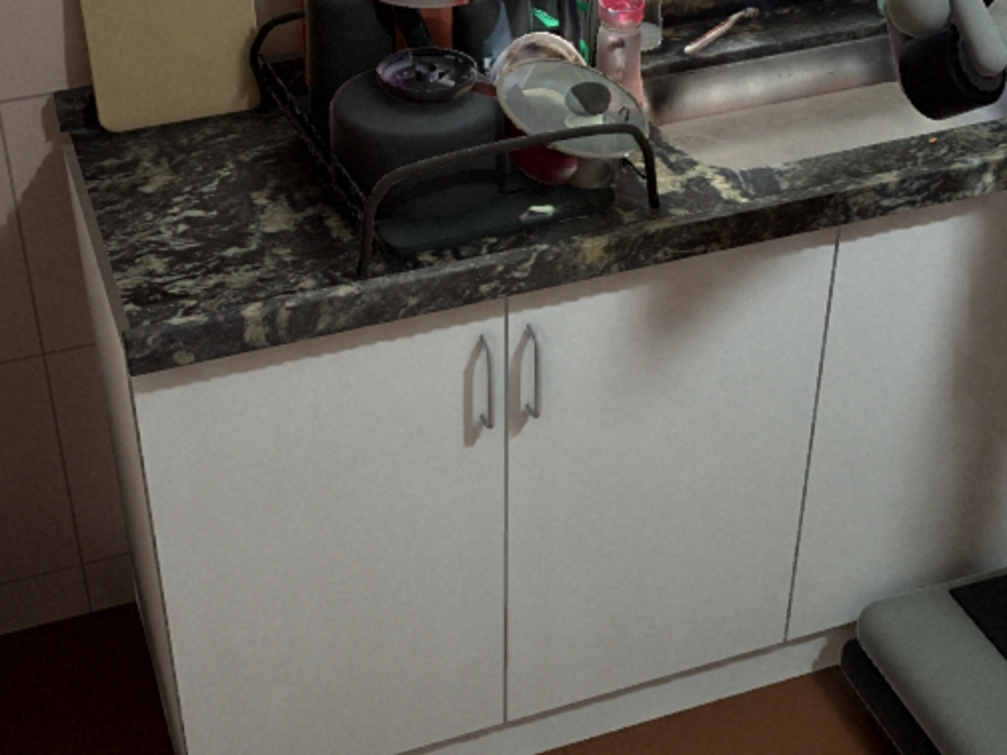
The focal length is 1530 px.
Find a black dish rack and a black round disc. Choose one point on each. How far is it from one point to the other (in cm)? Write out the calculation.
Black dish rack: pixel (413, 237), depth ~ 178.6 cm
Black round disc: pixel (461, 67), depth ~ 187.9 cm
Difference across the image ~ 21.6 cm
Depth difference = 187.9 - 178.6 = 9.3 cm
Total distance = sqrt(difference across the image**2 + depth difference**2) = sqrt(21.6**2 + 9.3**2) = 23.5 cm
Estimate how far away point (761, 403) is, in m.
2.03
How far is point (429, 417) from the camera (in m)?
1.86
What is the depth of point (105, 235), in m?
1.85
